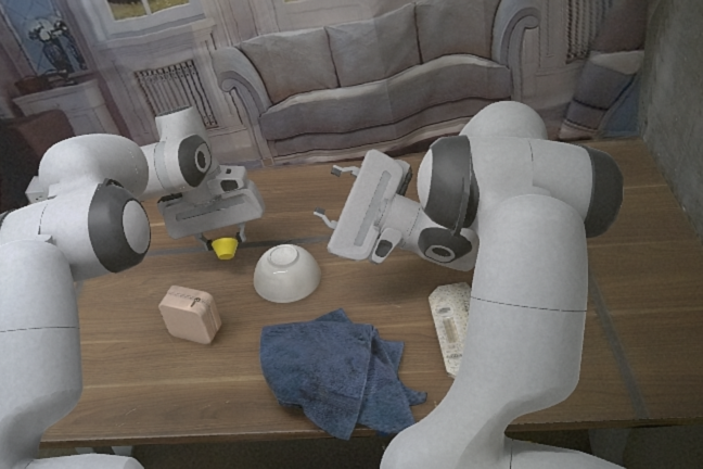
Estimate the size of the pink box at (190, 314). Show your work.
Physical size ≈ 12.4 cm
Edges: (158, 306), (221, 322)
Size in pixels = sqrt((221 - 158)^2 + (322 - 306)^2) = 65 px
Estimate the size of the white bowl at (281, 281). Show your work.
Physical size ≈ 13.5 cm
Edges: (253, 273), (320, 273)
Size in pixels = 320 - 253 = 67 px
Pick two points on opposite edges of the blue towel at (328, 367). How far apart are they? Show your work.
Physical size ≈ 31.0 cm
Edges: (261, 330), (412, 413)
Size in pixels = sqrt((412 - 261)^2 + (413 - 330)^2) = 172 px
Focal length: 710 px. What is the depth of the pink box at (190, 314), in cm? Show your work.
Distance = focal length * physical size / size in pixels = 710 * 12.4 / 65 = 135.4 cm
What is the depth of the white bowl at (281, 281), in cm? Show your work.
Distance = focal length * physical size / size in pixels = 710 * 13.5 / 67 = 143.1 cm
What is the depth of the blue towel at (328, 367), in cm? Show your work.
Distance = focal length * physical size / size in pixels = 710 * 31.0 / 172 = 128.0 cm
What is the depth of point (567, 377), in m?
0.670
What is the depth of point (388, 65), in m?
1.527
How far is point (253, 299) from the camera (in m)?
1.434
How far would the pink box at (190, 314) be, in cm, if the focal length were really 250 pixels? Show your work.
Distance = focal length * physical size / size in pixels = 250 * 12.4 / 65 = 47.7 cm
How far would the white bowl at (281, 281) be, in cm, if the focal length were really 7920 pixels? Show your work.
Distance = focal length * physical size / size in pixels = 7920 * 13.5 / 67 = 1595.8 cm
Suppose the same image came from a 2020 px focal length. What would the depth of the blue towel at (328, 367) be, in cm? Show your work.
Distance = focal length * physical size / size in pixels = 2020 * 31.0 / 172 = 364.1 cm
